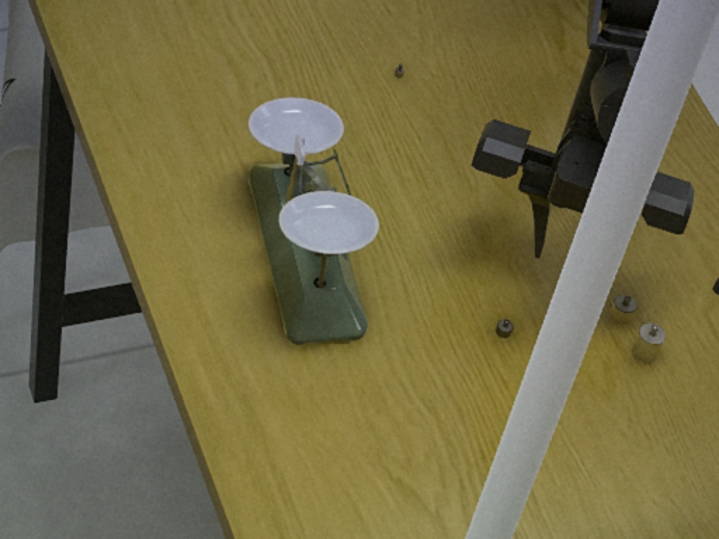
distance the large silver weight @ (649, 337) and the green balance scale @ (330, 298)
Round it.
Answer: 1 foot.
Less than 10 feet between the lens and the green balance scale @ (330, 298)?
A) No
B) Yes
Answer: B
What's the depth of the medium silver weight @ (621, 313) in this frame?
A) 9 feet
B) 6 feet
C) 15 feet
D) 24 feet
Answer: B
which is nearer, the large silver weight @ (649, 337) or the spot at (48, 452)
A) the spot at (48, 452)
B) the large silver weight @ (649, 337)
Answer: B
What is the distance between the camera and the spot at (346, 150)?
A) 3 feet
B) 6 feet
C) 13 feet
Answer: B
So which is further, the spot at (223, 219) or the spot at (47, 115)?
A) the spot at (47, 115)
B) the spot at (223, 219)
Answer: A
